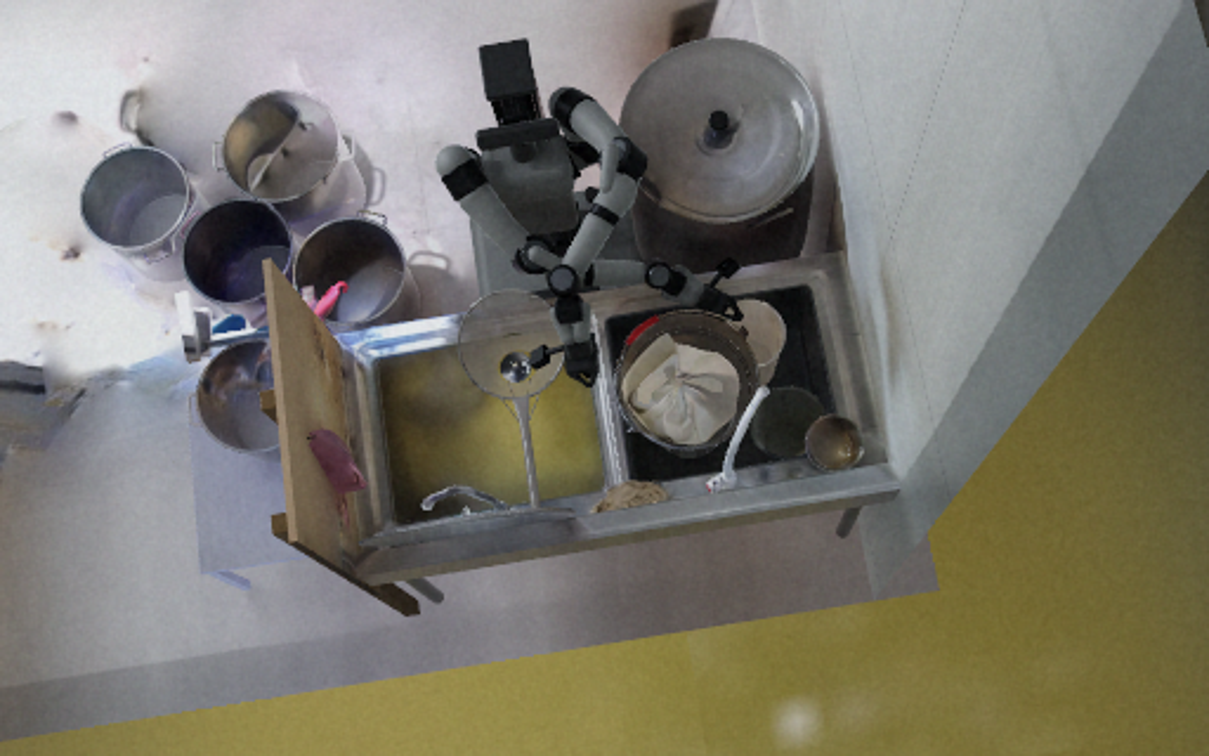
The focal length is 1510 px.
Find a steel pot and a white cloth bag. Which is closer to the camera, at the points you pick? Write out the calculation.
Steel pot: at (293, 140), depth ≈ 443.3 cm
White cloth bag: at (695, 409), depth ≈ 339.1 cm
Compare the depths: 339.1 < 443.3
Closer to the camera: white cloth bag
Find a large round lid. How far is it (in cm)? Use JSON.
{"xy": [719, 119], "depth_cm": 340.1}
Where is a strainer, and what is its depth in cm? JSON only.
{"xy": [475, 327], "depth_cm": 355.6}
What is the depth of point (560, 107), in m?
3.283
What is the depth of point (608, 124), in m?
3.192
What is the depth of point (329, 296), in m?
3.845
